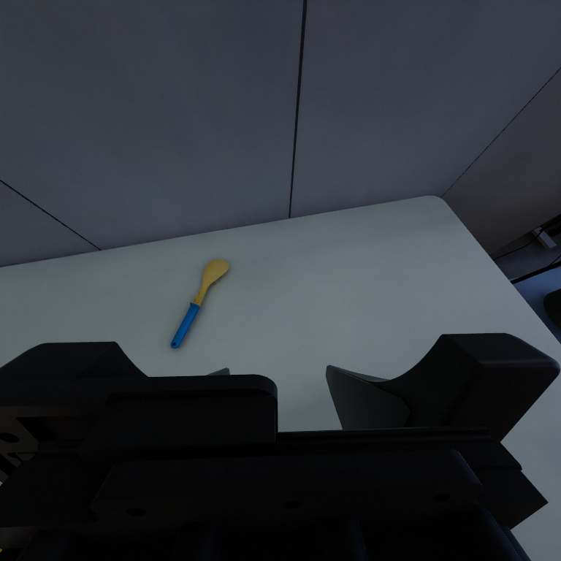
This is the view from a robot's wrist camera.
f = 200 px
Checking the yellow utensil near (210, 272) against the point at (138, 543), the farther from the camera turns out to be the yellow utensil near (210, 272).
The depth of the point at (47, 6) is 16 centimeters.
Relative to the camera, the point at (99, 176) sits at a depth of 28 centimeters.
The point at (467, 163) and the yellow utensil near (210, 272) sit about 58 centimeters from each other.
